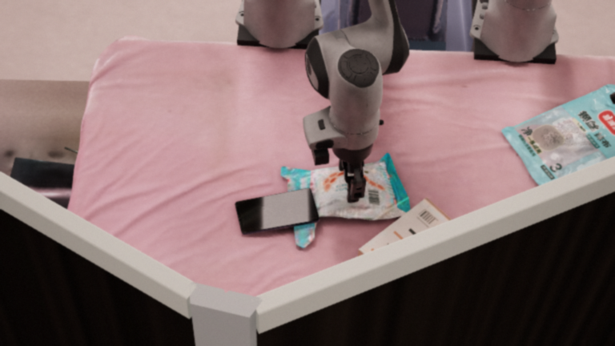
Estimate how far from the lens the surface at column 252, row 59 is. In m, please. -> ~2.30 m
The surface at column 510, row 248 vs the surface at column 162, row 114: is the first one nearer the camera? -> yes
What is the distance between the surface at column 510, row 248 and the black smartphone at column 287, row 203, measured point to point, in m? -> ~1.16 m
Is the black smartphone at column 287, row 203 farther from the camera than the surface at column 338, row 306? -> yes
The surface at column 252, row 59 from the surface at column 162, row 114, distance, in m? -> ~0.23 m
what is distance of the surface at column 283, row 104 to the camera
In m, please. -> ~2.23 m
Depth to the surface at column 356, row 239, please. In m, please. -> ~2.05 m
Give me the direct distance from the surface at column 338, row 306 to the surface at column 283, row 104. In m, please. -> ~1.38 m
